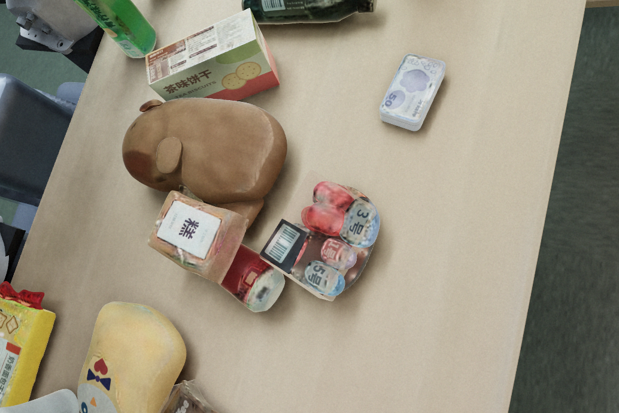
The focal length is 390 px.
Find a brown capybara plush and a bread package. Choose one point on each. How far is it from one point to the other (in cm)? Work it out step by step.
Brown capybara plush: at (200, 155), depth: about 45.8 cm
Bread package: at (185, 236), depth: about 42.9 cm
Difference across the image: about 9.6 cm
Depth difference = 45.8 - 42.9 = 2.9 cm
Total distance = sqrt(difference across the image^2 + depth difference^2) = sqrt(9.6^2 + 2.9^2) = 10.0 cm
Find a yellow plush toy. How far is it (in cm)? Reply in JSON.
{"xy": [116, 409], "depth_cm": 44.4}
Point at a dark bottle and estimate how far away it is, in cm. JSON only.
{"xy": [269, 0], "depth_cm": 50.9}
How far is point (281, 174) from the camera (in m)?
0.51
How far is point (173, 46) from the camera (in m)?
0.49
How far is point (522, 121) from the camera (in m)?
0.42
